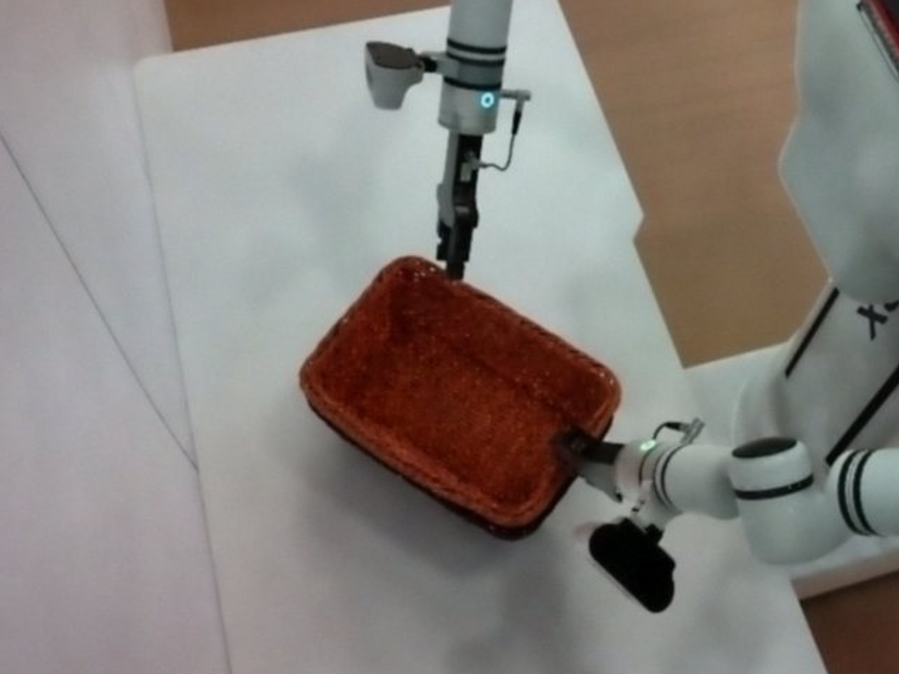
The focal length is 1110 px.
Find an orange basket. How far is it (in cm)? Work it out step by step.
Position in the image: (336, 360)
Edges: (404, 473), (510, 307)
Span in the image = sqrt((510 - 404)^2 + (473 - 307)^2) = 197 px
Real span: about 21.3 cm
Depth = focal length * real span / span in the image = 1110 * 21.3 / 197 = 120.0 cm
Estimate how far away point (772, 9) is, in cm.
261.6
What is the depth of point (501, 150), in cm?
146.2
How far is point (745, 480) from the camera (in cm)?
79.3
